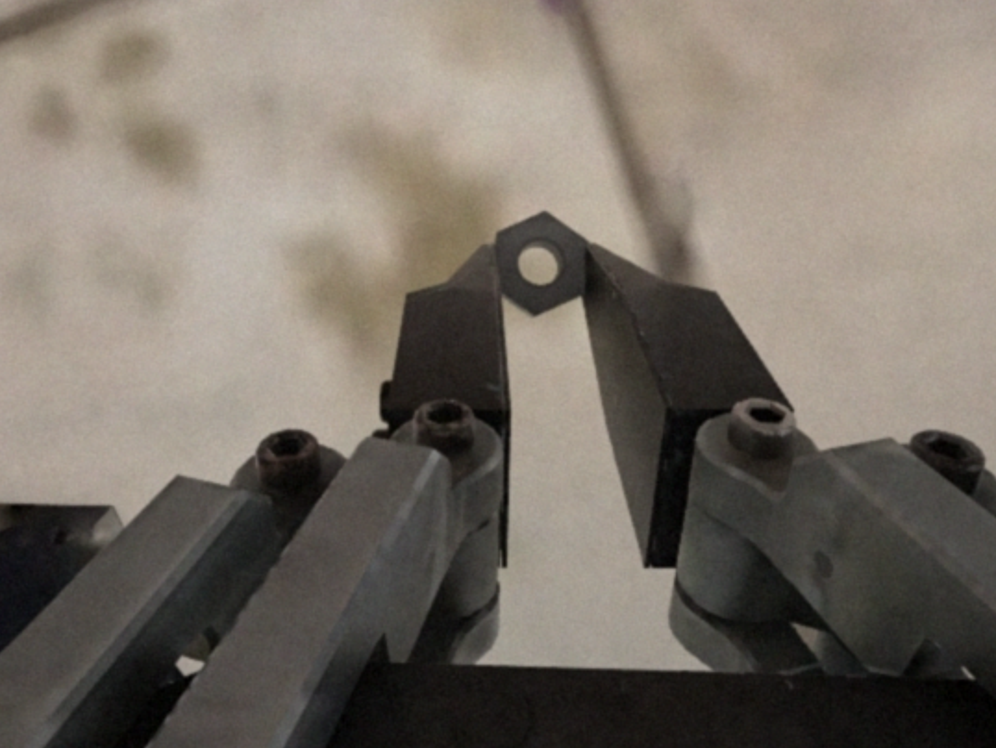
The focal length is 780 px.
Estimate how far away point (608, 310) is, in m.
0.10
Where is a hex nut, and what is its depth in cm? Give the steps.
Position in the image: (569, 280)
Endpoints: (523, 220), (561, 305)
Apparent size = sqrt((561 - 523)^2 + (305 - 220)^2) = 93 px
Actual size ≈ 1.5 cm
Distance = focal length * actual size / apparent size = 780 * 1.5 / 93 = 12.6 cm
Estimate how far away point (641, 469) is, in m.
0.08
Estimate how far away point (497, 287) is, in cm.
9.9
